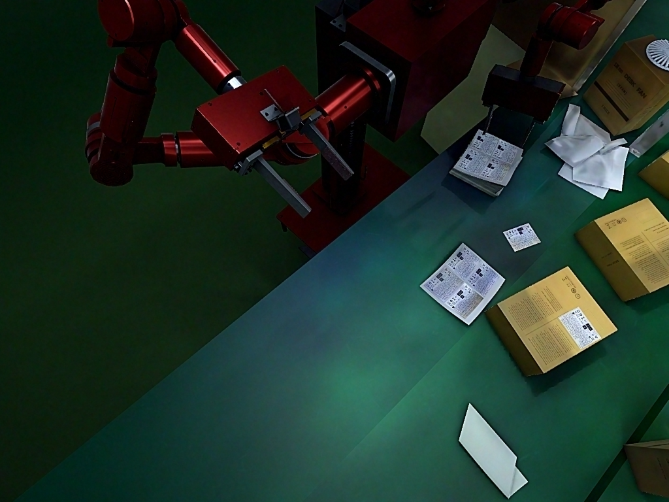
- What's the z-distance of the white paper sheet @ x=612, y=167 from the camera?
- It's roughly 1136 millimetres from the lens.
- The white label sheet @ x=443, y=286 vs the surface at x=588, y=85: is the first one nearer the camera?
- Yep
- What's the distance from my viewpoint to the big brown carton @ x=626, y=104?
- About 1126 millimetres from the camera.
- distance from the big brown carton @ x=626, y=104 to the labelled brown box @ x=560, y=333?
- Best guess: 756 millimetres.
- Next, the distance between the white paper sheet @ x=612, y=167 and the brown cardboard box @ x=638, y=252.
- approx 326 millimetres
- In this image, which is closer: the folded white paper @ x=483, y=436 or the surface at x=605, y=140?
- It looks like the folded white paper @ x=483, y=436 is nearer.
